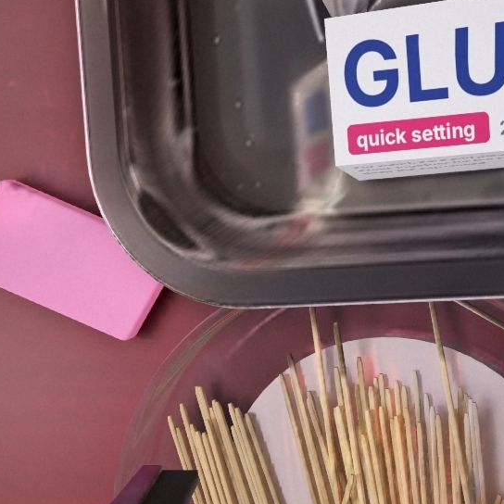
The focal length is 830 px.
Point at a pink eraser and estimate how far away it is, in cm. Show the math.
Pixel: (68, 260)
Endpoints: (45, 306), (86, 211)
Size in the image = √((86 - 45)² + (306 - 211)²) = 103 px
True size ≈ 3.1 cm
Depth = focal length · true size / size in the image = 830 · 3.1 / 103 = 25.0 cm
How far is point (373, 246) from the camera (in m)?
0.219
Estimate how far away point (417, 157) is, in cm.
20.5
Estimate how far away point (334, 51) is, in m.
0.205
